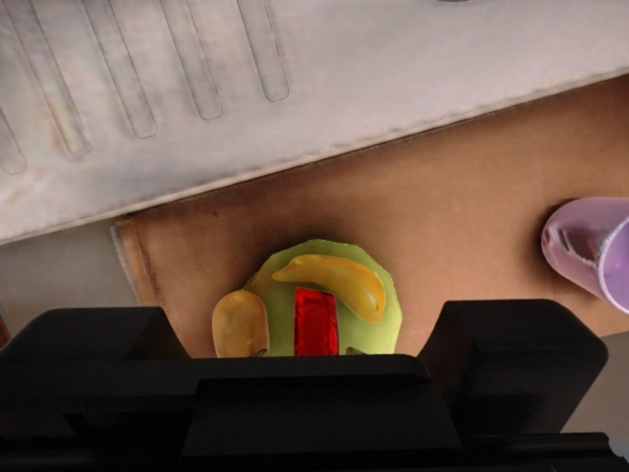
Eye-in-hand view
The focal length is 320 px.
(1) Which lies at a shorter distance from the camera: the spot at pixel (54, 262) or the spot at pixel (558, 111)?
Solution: the spot at pixel (54, 262)
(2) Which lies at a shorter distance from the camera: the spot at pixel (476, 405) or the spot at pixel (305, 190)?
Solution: the spot at pixel (476, 405)
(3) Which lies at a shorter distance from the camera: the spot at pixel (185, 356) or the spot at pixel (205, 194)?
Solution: the spot at pixel (185, 356)
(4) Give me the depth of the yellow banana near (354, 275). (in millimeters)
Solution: 164 mm
